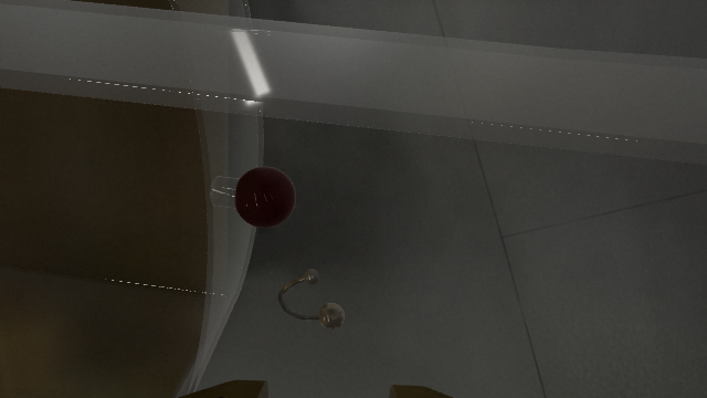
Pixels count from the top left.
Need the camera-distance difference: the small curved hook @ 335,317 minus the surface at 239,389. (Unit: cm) The small curved hook @ 335,317 is 2.8 cm farther back.
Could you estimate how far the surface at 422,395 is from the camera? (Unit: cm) It's about 8.6 cm away.
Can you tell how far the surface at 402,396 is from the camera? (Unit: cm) I'd say 8.5 cm.
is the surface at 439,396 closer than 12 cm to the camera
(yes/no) Yes.
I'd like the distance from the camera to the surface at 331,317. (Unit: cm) Maybe 11.3 cm.
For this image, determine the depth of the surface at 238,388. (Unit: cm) Roughly 8.6 cm from the viewpoint.
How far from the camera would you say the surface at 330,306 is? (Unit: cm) About 11.4 cm from the camera.
